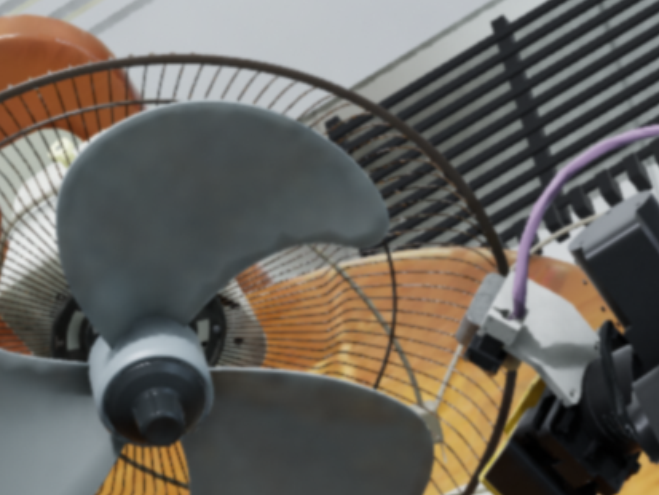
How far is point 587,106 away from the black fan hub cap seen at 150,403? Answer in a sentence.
The black fan hub cap seen at 150,403 lies at a distance from point 587,106 of about 1.90 m.
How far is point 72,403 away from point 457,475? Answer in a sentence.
Point 457,475 lies at a distance from point 72,403 of about 0.44 m.
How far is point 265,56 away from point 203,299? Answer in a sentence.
Point 203,299 lies at a distance from point 265,56 of about 2.00 m.
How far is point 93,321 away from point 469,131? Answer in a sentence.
Point 469,131 lies at a distance from point 93,321 of about 1.95 m.
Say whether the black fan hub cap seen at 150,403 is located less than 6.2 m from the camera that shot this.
Yes.
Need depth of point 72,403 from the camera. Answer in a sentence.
The range from the camera to point 72,403 is 3.45 m.
